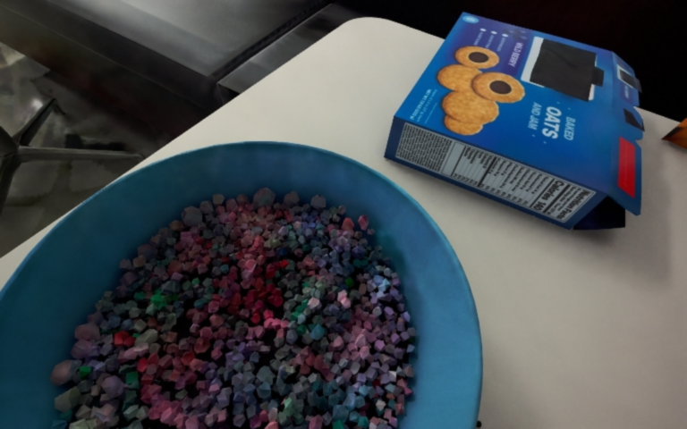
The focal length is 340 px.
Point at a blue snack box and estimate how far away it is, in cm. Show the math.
Location: (542, 114)
Opposite edges: (422, 74), (641, 160)
Apparent span = sqrt((641 - 422)**2 + (160 - 74)**2) = 235 px
Actual span ~ 16.6 cm
Depth = focal length * actual span / apparent span = 340 * 16.6 / 235 = 24.0 cm
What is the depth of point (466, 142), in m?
0.227
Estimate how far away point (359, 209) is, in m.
0.179
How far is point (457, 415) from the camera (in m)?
0.112
